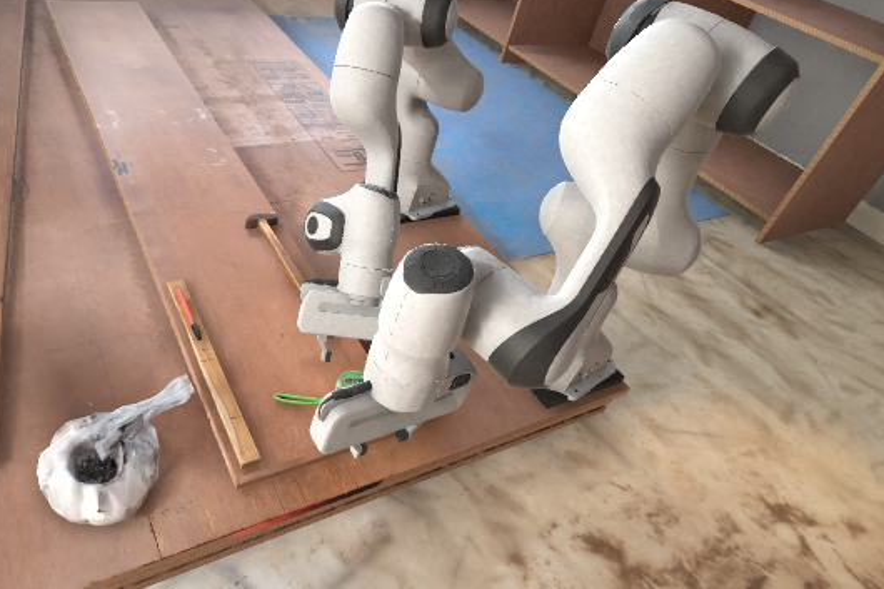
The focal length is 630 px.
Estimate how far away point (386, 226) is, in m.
0.989
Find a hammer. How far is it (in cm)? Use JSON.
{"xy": [296, 276], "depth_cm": 124.1}
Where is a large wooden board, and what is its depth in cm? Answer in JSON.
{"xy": [145, 85], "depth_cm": 178.9}
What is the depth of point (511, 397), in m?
1.181
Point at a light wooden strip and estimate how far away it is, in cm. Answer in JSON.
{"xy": [212, 381], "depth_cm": 101.8}
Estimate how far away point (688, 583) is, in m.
1.058
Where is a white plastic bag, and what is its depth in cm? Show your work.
Pixel: (100, 446)
Edges: (106, 412), (143, 501)
Apparent span = √((143 − 106)² + (501 − 412)²) = 96 px
Physical span ≈ 14.5 cm
Distance from the camera = focal length × physical span / apparent span = 630 × 14.5 / 96 = 95.2 cm
